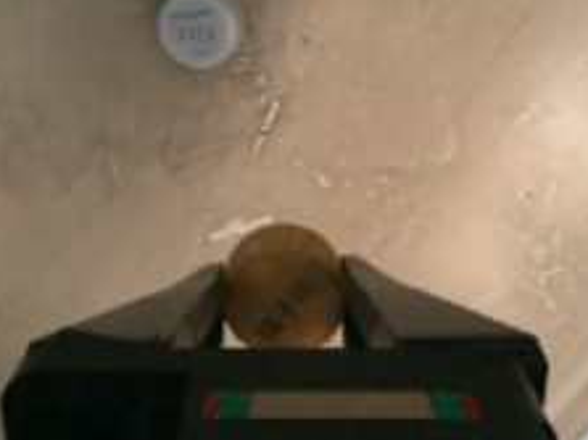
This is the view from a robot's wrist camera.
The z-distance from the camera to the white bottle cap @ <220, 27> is 25 centimetres.
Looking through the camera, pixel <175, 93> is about 28 centimetres away.
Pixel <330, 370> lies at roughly 10 centimetres from the camera.
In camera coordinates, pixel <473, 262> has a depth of 30 centimetres.
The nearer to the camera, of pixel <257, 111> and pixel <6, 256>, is pixel <257, 111>.
